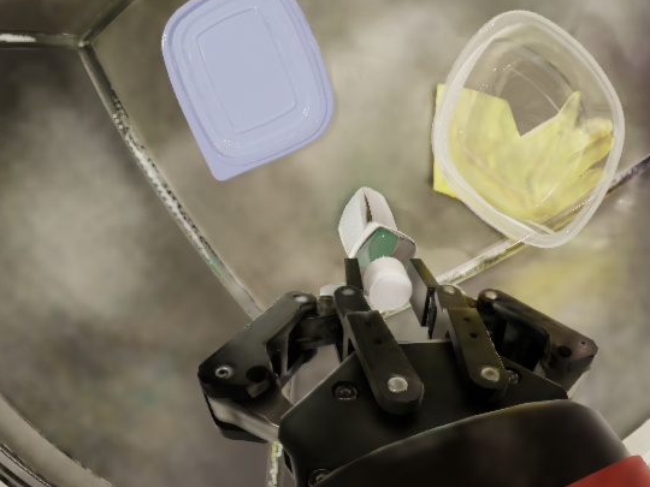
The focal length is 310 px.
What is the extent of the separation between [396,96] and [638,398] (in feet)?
0.93

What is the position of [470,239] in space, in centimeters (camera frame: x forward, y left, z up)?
(27.7, -14.0, 0.4)

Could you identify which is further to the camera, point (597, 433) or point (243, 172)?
point (243, 172)

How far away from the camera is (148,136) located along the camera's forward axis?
23.4cm

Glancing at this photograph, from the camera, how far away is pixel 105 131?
20.4 cm

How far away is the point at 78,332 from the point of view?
13.0 centimetres

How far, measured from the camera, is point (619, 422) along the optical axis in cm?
10.2

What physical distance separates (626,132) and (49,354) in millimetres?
531

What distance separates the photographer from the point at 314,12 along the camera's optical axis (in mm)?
196

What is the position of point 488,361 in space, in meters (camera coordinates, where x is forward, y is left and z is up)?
(0.076, -0.046, -0.034)

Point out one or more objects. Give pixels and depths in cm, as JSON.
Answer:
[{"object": "clear plastic container", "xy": [512, 84], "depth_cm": 20.7}, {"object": "blue lid", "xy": [259, 75], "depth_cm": 21.6}]

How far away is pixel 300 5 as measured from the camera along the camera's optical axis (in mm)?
193

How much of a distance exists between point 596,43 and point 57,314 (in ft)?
1.62

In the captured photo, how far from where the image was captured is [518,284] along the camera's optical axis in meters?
0.24

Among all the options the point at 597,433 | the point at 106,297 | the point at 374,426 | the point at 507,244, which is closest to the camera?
the point at 597,433

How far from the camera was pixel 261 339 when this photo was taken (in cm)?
9.3

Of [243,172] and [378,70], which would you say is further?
[243,172]

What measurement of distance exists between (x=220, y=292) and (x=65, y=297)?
154 mm
